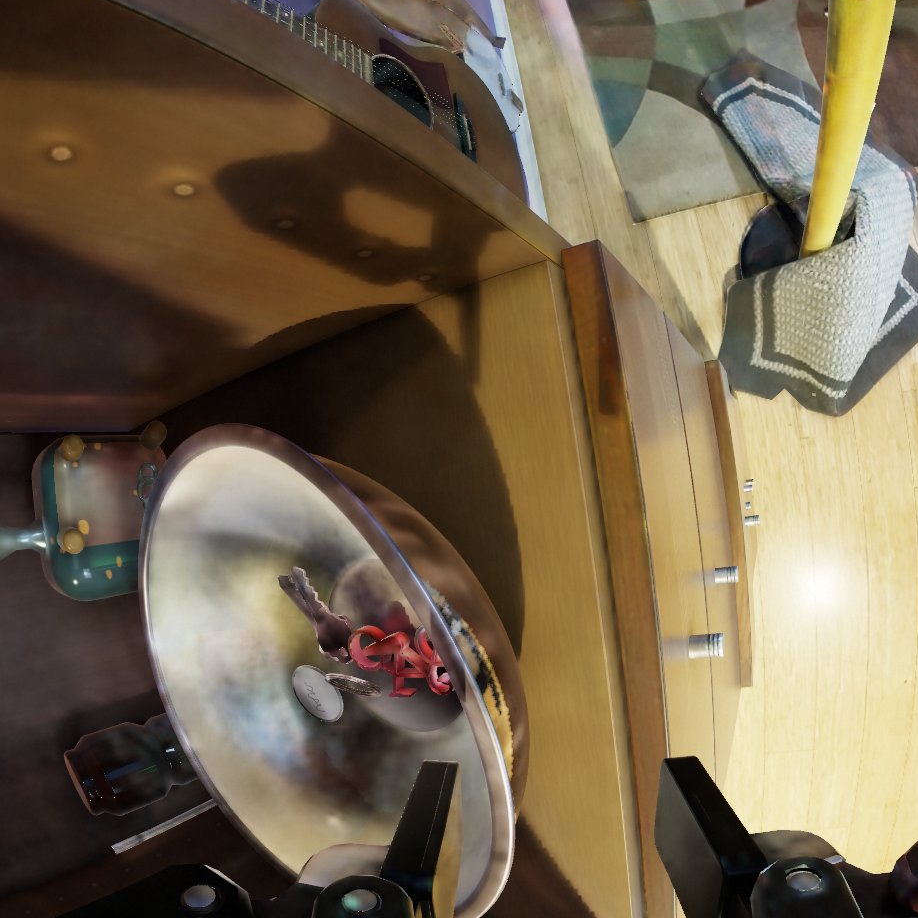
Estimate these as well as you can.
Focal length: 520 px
Input: Is the tool tip left of the teal pedestal ornament?
Output: no
Input: Along the gripper's pointing direction, how far is the fingertip plane from the teal pedestal ornament?
Output: ~10.2 centimetres
Input: Forward gap along the approach axis between gripper tips and point (295, 706)?
Output: ~14.1 centimetres
Input: Which way, up or down in the wrist camera picture, should the jaws move so they point straight at point (548, 839)?
Output: down
Input: Do we move right or left to line up with point (389, 373)?
Output: left
Input: how far till the fingertips are even with point (548, 839)
Output: ~10.5 centimetres
Input: Do I correct left or right to get aligned with point (295, 706)?
Output: left
